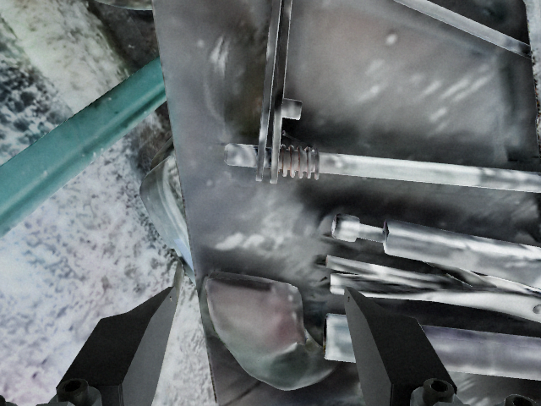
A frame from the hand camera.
**Question:** If I'm looking through this camera, how far away is the curved greenish-pink shard located at <269, 346> in inches?
**Answer:** 10.9 inches

**Question:** Looking at this photo, is the point at <297, 207> farther from the camera than the point at <481, 82>? Return a boolean.
**Answer:** true

**Question:** Guess how far the metal rod located at <379, 170> is from the lens. I need it in inches.
**Answer:** 9.4 inches

